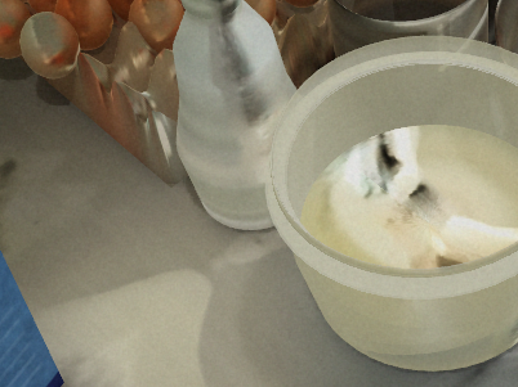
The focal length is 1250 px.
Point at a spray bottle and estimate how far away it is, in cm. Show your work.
Pixel: (224, 63)
Endpoints: (174, 54), (275, 40)
Span in the image = √((275 - 174)² + (54 - 40)²) = 102 px
True span ≈ 6.2 cm
Distance from the camera = focal length · true span / span in the image = 1250 · 6.2 / 102 = 76.0 cm
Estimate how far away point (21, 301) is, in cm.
71.3
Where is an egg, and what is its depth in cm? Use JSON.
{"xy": [1, 16], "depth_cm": 91.1}
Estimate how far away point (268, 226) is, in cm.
83.9
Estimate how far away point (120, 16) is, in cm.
93.7
